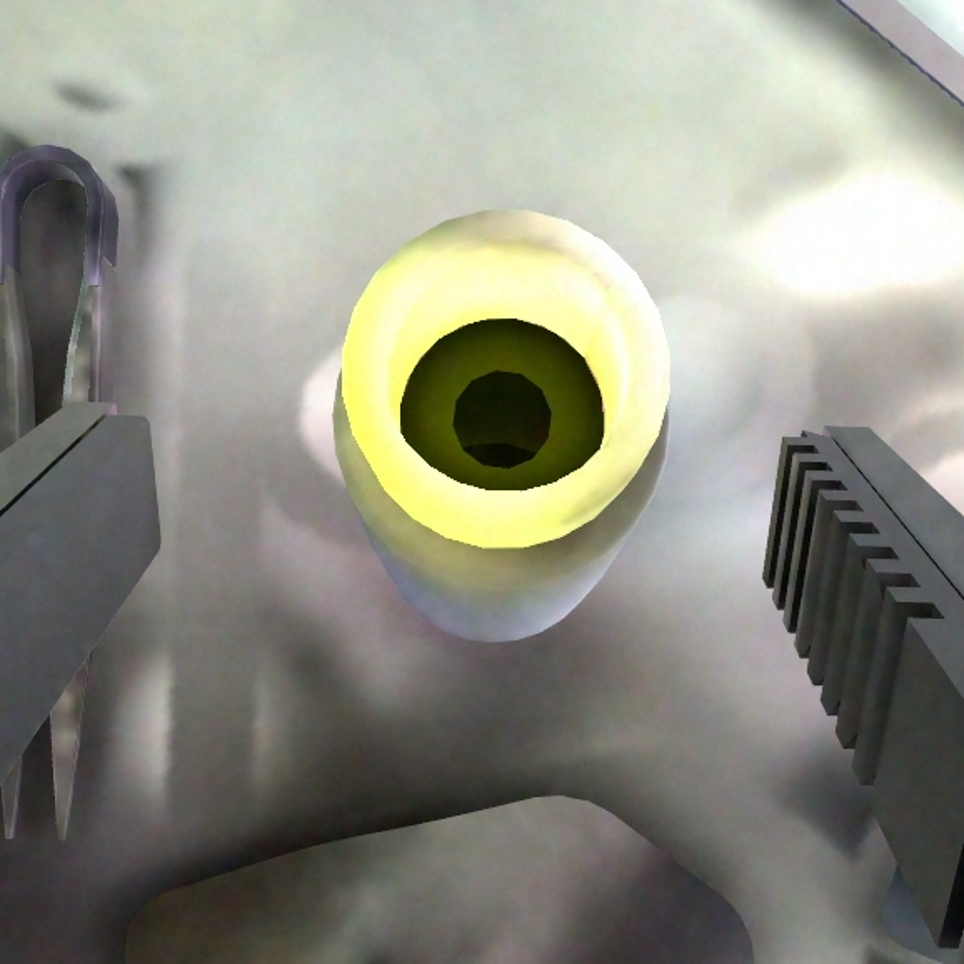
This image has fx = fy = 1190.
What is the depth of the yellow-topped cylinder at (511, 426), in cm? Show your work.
Physical size ~ 3.0 cm
Opposite edges: (333, 426), (672, 426)
Size in pixels = 672 - 333 = 339 px
Depth = focal length * physical size / size in pixels = 1190 * 3.0 / 339 = 10.5 cm
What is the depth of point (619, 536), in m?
0.108
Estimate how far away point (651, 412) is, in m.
0.090
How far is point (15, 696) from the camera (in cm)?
6.9
